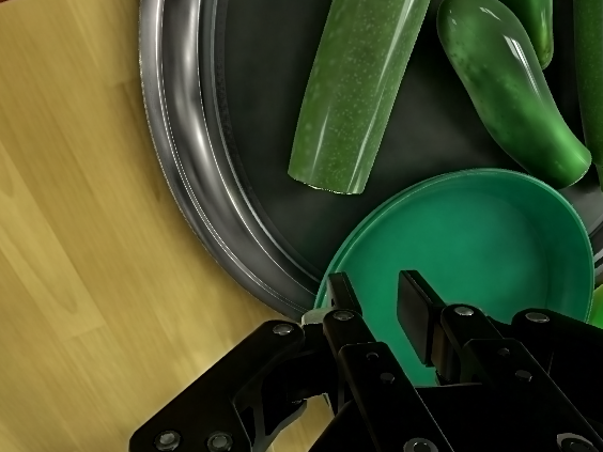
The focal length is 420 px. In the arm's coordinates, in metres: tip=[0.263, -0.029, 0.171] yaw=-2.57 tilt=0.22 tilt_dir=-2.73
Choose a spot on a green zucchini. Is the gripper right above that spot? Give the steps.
Green zucchini: at (334, 129)
Going straight down, the gripper lands at: (313, 234)
Gap right in the image ~ -0.001 m
Gap up in the image ~ 0.061 m
Image right, in the arm's axes = (cos(yaw), sin(yaw)) = (cos(-2.57), sin(-2.57)) = (-0.841, -0.541)
Image up, in the arm's axes = (-sin(yaw), cos(yaw)) = (0.541, -0.841)
Move = gap right * image right + gap up * image up = -0.001 * (-0.841, -0.541) + 0.061 * (0.541, -0.841) = (0.034, -0.051) m
New position = tip + move = (0.263, -0.029) + (0.034, -0.051) = (0.297, -0.080) m
Length of the move = sqrt(0.034**2 + (-0.051)**2) = 0.061 m
Lined up (within 0.02 m)? 0.061 >= 0.02, so no
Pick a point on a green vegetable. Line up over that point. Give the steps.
Green vegetable: at (491, 27)
Going straight down, the gripper lands at: (313, 234)
Gap right in the image ~ 0.075 m
Gap up in the image ~ 0.099 m
Image right, in the arm's axes = (cos(yaw), sin(yaw)) = (cos(-2.57), sin(-2.57)) = (-0.841, -0.541)
Image up, in the arm's axes = (-sin(yaw), cos(yaw)) = (0.541, -0.841)
Move = gap right * image right + gap up * image up = 0.075 * (-0.841, -0.541) + 0.099 * (0.541, -0.841) = (-0.010, -0.124) m
New position = tip + move = (0.263, -0.029) + (-0.010, -0.124) = (0.253, -0.153) m
Length of the move = sqrt((-0.010)**2 + (-0.124)**2) = 0.124 m
Lined up already (within 0.02 m)? 0.124 >= 0.02, so no
